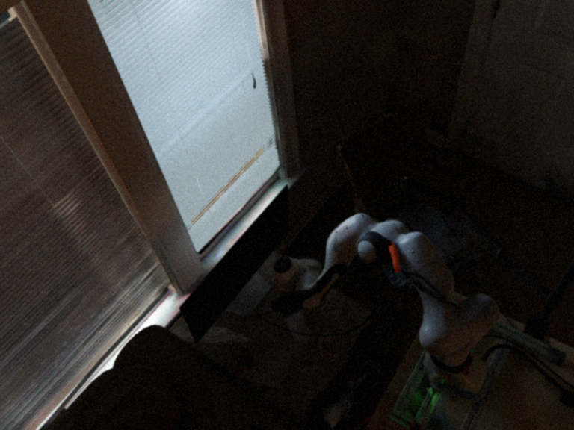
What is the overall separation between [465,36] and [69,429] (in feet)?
7.93

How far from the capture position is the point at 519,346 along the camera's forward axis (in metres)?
1.98

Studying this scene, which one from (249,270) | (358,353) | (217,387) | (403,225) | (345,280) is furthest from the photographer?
(345,280)

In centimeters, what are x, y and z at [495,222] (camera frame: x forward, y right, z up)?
(314.3, 113.3, -3.9)

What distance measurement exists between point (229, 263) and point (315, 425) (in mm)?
743

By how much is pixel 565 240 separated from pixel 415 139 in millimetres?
1019

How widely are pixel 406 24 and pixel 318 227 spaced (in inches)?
46.04

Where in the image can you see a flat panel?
[244,281]

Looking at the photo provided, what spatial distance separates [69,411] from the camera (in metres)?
2.04

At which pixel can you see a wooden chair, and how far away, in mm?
[354,145], 2424 mm

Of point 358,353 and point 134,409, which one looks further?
point 358,353

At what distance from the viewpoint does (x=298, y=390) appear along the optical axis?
2.17 m

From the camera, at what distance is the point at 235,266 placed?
2.13 metres

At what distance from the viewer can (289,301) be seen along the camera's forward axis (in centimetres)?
213.5

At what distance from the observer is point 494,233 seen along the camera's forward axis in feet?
10.19

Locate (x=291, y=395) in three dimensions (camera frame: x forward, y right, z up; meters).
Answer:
(2.166, 0.015, -0.677)

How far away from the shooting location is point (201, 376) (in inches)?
82.02

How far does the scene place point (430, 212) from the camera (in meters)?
2.72

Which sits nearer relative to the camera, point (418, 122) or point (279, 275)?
point (279, 275)
